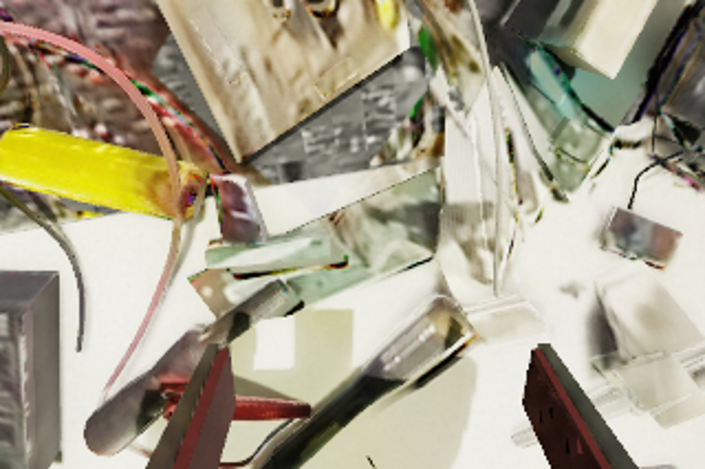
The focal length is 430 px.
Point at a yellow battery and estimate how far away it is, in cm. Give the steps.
Location: (38, 161)
Endpoints: (91, 202), (105, 143)
Size in the image = √((105 − 91)² + (202 − 143)²) = 61 px
Physical size ≈ 2.1 cm
Depth = focal length × physical size / size in the image = 430 × 2.1 / 61 = 14.8 cm
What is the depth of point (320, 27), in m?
0.148
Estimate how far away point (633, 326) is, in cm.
21.7
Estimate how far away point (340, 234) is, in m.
0.186
